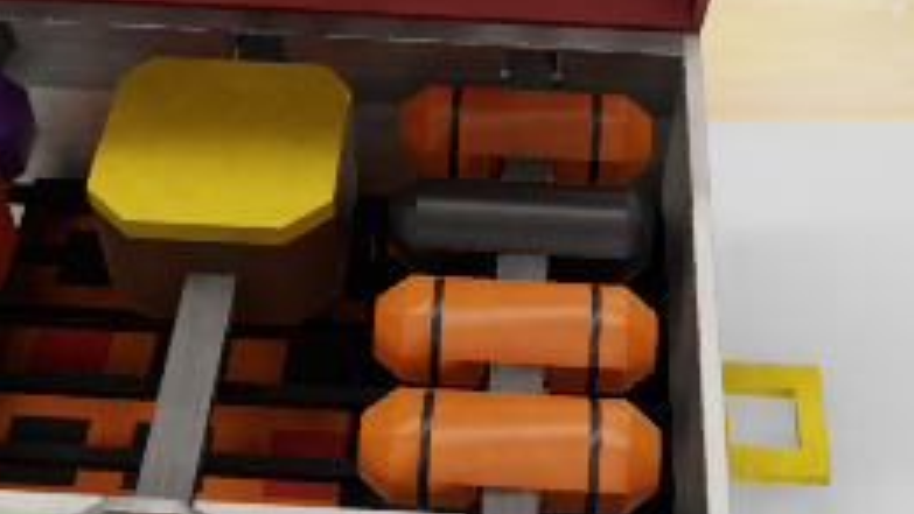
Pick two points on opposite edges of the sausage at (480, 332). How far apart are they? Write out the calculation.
Actual span ≈ 5.3 cm
Endpoints: (375, 326), (654, 342)
Span in pixels = √((654 - 375)² + (342 - 326)²) = 279 px
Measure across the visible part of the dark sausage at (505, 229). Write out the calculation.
Actual span ≈ 5.4 cm
Endpoints: (389, 223), (654, 237)
Span in pixels = √((654 - 389)² + (237 - 223)²) = 265 px
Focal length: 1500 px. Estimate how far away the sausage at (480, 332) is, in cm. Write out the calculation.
Depth = focal length × actual span / span in pixels = 1500 × 5.3 / 279 = 28.5 cm
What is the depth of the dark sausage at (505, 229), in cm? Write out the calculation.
Depth = focal length × actual span / span in pixels = 1500 × 5.4 / 265 = 30.6 cm
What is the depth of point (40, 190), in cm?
35.7
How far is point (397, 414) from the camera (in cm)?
26.7
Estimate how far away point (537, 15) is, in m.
0.337
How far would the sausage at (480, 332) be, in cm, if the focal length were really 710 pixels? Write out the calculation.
Depth = focal length × actual span / span in pixels = 710 × 5.3 / 279 = 13.5 cm
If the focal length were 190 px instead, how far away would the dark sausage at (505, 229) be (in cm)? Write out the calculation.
Depth = focal length × actual span / span in pixels = 190 × 5.4 / 265 = 3.9 cm
